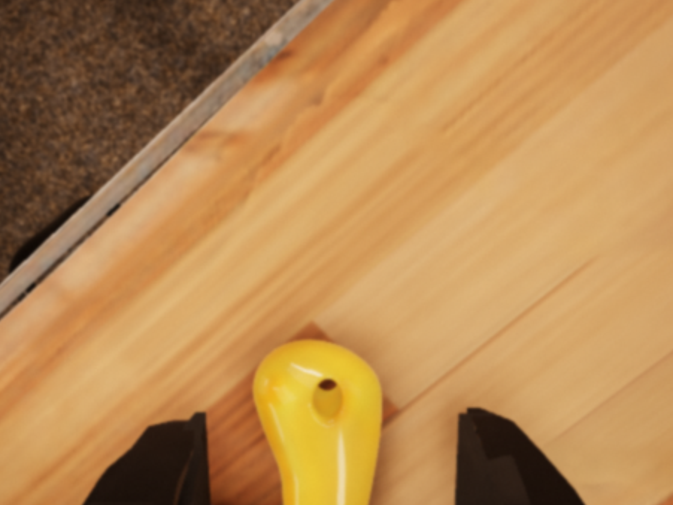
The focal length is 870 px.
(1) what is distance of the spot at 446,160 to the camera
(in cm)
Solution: approx. 18.1 centimetres
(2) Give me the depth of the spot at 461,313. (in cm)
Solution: approx. 19.1 centimetres
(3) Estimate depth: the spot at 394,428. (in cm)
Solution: approx. 19.9 centimetres
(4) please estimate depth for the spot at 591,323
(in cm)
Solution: approx. 19.1 centimetres
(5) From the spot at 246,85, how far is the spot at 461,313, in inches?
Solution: approx. 2.6 inches
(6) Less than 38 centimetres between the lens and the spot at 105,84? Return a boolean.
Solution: false
